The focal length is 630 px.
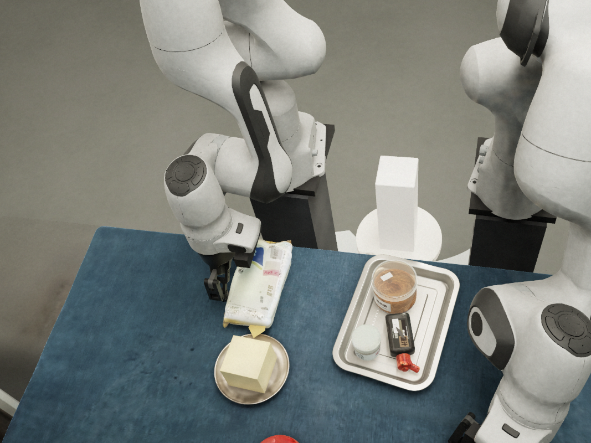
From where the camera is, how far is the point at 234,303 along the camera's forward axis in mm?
1199

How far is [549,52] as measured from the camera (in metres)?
0.691

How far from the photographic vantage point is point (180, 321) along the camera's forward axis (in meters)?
1.252

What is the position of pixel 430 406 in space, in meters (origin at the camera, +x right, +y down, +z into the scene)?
(0.231, 0.318, 1.079)

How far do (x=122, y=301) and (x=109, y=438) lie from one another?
280mm

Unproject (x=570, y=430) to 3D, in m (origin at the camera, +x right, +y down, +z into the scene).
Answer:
(0.449, 0.342, 1.022)

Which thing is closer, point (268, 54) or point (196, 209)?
point (196, 209)

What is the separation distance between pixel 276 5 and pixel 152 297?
622 millimetres

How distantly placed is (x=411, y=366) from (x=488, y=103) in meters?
0.469

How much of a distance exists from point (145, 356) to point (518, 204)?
0.783 m

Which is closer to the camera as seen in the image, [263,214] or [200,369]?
[200,369]

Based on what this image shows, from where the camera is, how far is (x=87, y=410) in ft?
3.838

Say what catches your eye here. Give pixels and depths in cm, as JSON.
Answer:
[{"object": "clear plastic jar", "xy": [384, 304], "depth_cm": 116.7}, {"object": "pale yellow cube", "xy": [238, 363], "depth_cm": 110.2}, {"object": "small black ink bottle", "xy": [401, 341], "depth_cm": 112.1}]

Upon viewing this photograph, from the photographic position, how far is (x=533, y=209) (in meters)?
1.250

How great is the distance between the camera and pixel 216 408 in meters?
1.134

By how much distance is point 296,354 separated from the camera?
3.849ft

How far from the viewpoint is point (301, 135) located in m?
1.336

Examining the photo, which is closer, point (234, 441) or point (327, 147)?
point (234, 441)
